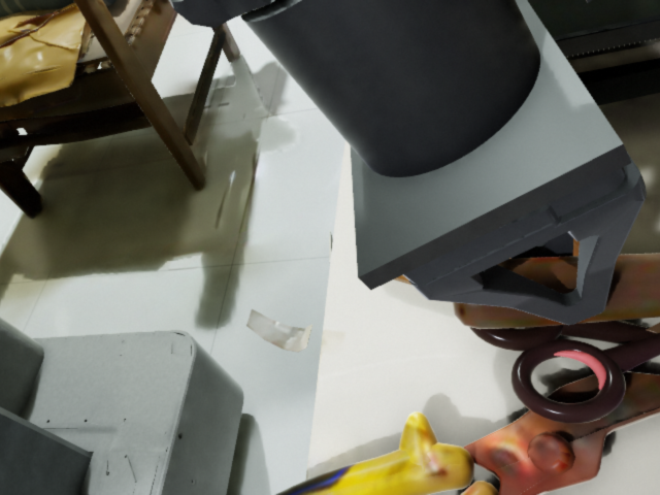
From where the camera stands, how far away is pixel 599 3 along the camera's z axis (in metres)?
0.278

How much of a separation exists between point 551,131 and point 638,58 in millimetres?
172

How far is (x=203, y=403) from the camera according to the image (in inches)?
34.56

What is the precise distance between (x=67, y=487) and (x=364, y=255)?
787mm

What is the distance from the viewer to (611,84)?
264 millimetres

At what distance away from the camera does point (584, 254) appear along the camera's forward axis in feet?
0.583

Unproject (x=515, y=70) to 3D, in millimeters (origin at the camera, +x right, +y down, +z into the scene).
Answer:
(44, -42, 135)

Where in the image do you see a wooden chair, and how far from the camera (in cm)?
[60,119], 134.1 cm

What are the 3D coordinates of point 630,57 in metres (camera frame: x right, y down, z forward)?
(0.139, -0.088, 0.258)

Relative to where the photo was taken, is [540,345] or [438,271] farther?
[540,345]

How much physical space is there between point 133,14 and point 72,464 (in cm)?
95.6

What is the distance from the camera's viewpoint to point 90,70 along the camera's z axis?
1218mm

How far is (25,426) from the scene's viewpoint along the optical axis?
0.712 metres

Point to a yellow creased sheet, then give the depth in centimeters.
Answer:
(43, 35), 129.8 centimeters

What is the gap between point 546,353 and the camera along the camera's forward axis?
0.718ft

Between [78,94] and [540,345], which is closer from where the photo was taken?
[540,345]

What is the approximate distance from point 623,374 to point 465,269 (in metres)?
0.094

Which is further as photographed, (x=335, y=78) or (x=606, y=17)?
(x=606, y=17)

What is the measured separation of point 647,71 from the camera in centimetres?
25.8
